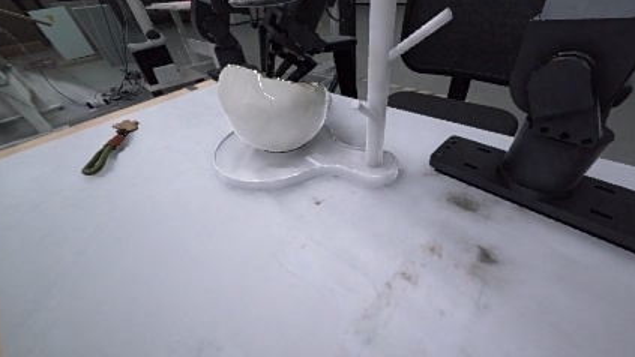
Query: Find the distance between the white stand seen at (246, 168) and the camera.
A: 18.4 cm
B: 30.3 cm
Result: B
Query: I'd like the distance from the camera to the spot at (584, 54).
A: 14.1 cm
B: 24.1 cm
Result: A
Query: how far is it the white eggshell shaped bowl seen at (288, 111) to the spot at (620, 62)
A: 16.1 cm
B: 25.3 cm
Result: B
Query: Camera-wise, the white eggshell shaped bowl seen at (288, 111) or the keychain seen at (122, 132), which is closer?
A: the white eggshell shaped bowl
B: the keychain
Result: A
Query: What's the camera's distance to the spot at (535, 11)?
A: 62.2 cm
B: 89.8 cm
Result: A
